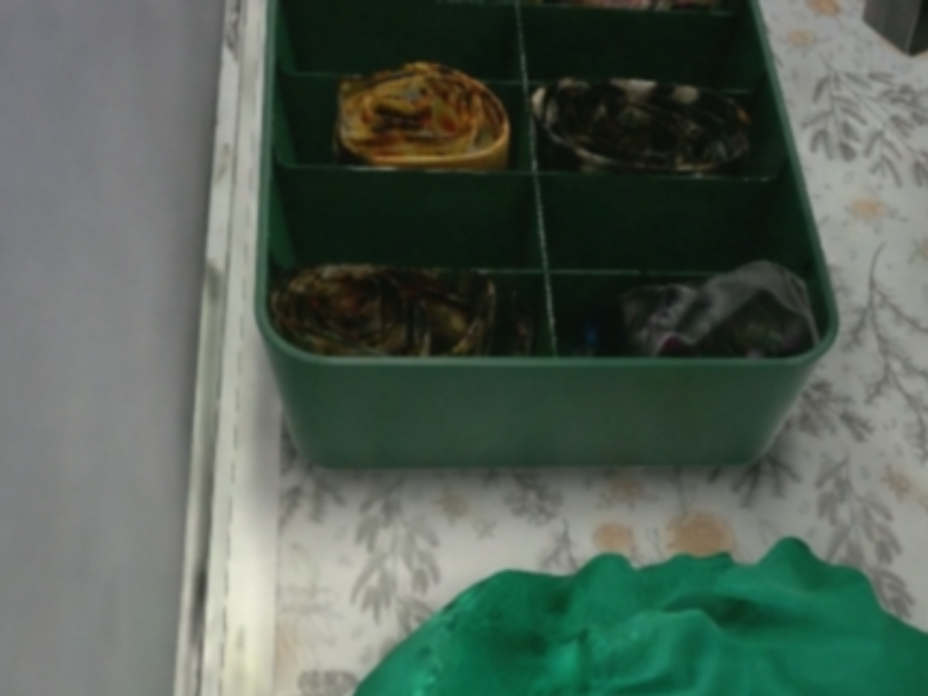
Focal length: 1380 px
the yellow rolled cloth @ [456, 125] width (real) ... 3.0 inches.
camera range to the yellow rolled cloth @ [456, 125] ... 25.0 inches.
